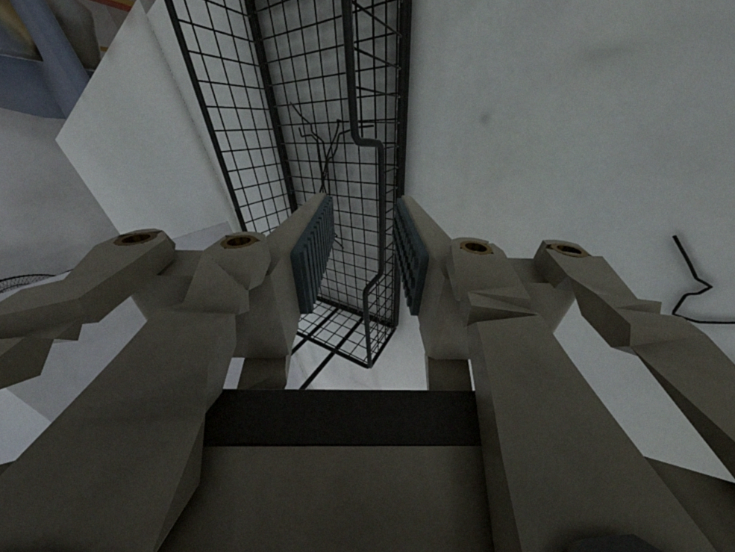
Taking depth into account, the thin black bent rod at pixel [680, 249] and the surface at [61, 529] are 0.191 m apart.
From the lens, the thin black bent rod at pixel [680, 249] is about 0.106 m away.
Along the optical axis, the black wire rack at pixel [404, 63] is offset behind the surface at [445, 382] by 0.078 m.
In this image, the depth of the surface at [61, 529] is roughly 0.013 m.
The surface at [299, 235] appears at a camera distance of 0.061 m.
